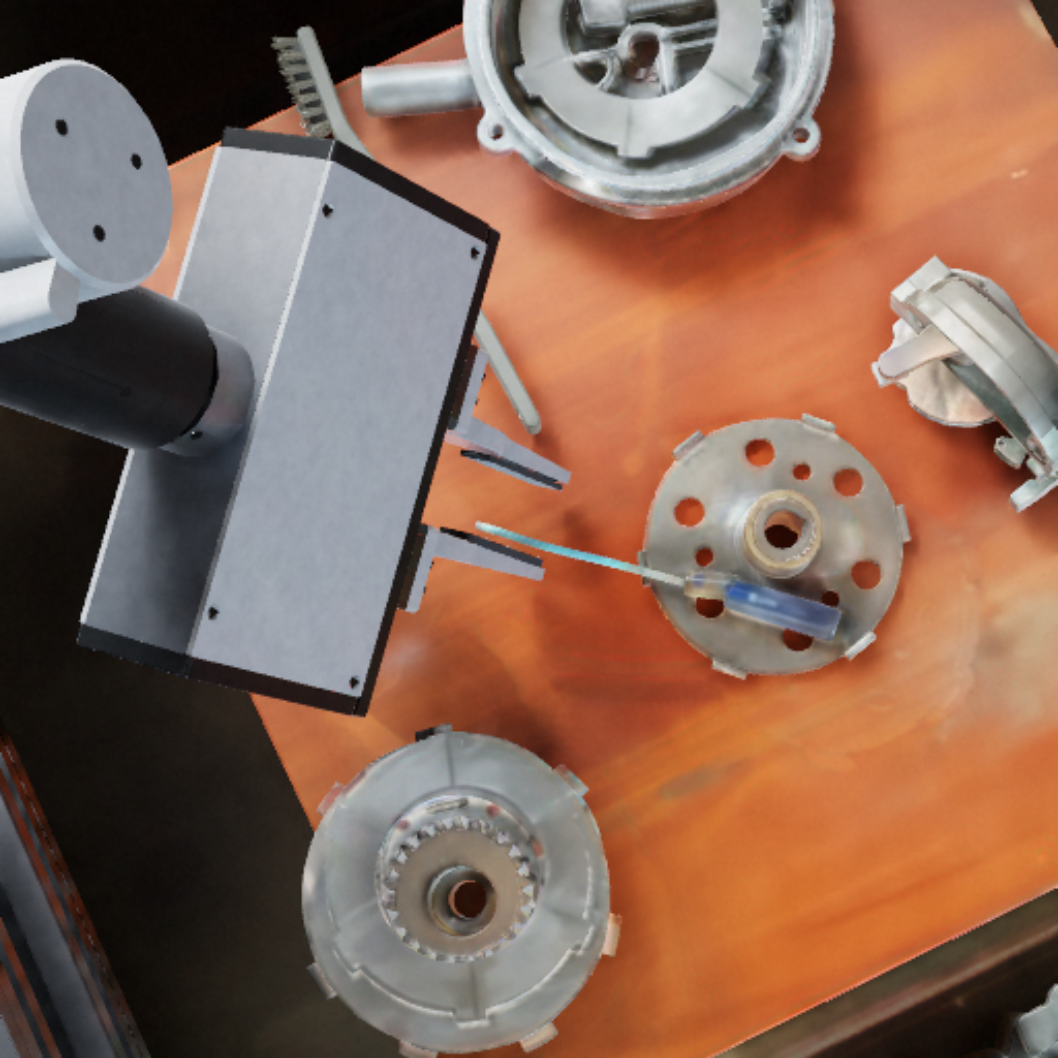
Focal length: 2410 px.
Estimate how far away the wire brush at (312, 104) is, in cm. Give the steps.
Physical size ≈ 1.5 cm
Opposite edges: (298, 111), (336, 93)
Apparent size = √((336 - 298)² + (111 - 93)²) = 42 px
Distance = focal length × physical size / apparent size = 2410 × 1.5 / 42 = 86.1 cm
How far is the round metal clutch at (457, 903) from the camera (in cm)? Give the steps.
Physical size ≈ 9.0 cm
Opposite edges: (452, 738), (462, 1022)
Apparent size = √((462 - 452)² + (1022 - 738)²) = 284 px
Distance = focal length × physical size / apparent size = 2410 × 9.0 / 284 = 76.4 cm
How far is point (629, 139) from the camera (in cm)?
83.0
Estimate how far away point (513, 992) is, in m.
0.766
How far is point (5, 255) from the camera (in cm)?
51.0
